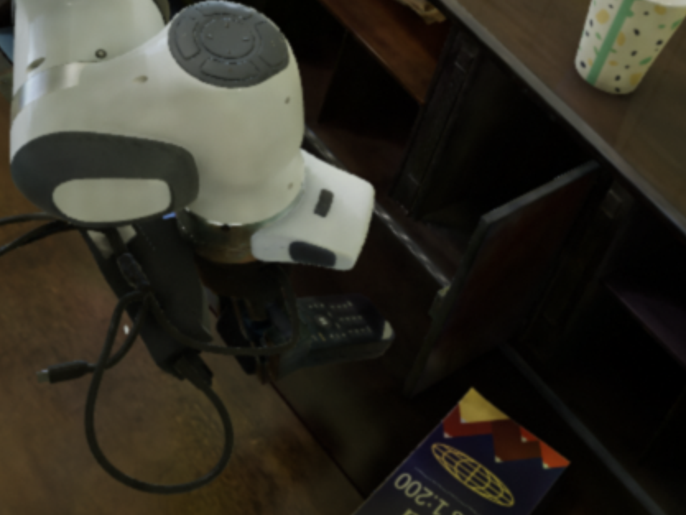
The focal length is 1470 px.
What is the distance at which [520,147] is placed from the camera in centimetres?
149.6

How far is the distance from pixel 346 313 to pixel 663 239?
0.307 m

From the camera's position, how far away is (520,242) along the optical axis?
1229 millimetres

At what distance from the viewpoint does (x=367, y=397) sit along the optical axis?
130.2 centimetres

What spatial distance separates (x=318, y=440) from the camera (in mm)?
1256

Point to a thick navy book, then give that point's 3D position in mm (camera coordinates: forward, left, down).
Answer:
(474, 453), at (1251, -111, 164)

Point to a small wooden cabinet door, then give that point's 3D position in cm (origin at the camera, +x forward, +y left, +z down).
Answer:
[528, 242], at (124.3, -15.8, -1.2)

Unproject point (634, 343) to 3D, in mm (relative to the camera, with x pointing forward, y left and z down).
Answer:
(1428, -284, 84)

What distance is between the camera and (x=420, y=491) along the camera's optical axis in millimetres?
1209

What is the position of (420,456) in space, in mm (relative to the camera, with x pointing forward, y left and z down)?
(1234, -65, 164)

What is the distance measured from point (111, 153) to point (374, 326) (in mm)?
412

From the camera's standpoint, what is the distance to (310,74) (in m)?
1.583

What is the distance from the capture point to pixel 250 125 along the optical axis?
2.874 feet

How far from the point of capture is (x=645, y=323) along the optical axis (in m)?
1.258
